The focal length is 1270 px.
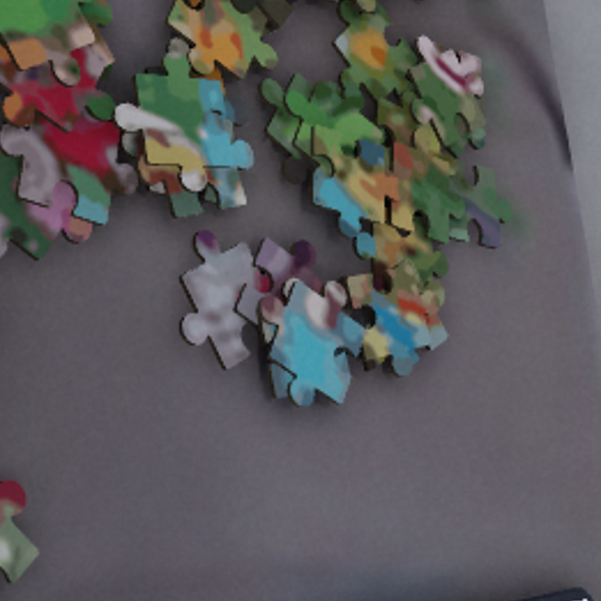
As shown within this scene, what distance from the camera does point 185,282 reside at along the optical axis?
0.328m

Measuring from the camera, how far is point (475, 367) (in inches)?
15.53

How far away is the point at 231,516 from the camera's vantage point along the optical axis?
326mm

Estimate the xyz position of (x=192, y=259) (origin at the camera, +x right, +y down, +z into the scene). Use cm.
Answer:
(-2.8, -1.1, 33.4)

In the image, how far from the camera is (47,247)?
0.999 ft

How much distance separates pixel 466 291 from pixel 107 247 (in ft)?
0.424

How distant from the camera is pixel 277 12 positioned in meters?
0.359

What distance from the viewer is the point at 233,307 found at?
33.6cm

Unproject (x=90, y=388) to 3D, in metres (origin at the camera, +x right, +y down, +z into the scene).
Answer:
(-0.050, 0.021, 0.308)

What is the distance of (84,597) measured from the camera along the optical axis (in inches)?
11.67

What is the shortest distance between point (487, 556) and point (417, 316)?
2.93 inches

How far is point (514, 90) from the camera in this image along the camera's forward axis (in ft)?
1.429

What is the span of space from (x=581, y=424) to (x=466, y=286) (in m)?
0.065

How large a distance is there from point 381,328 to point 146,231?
7.7cm

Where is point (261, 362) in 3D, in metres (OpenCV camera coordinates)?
(-0.010, 0.016, 0.342)

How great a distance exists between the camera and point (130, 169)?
0.321 metres
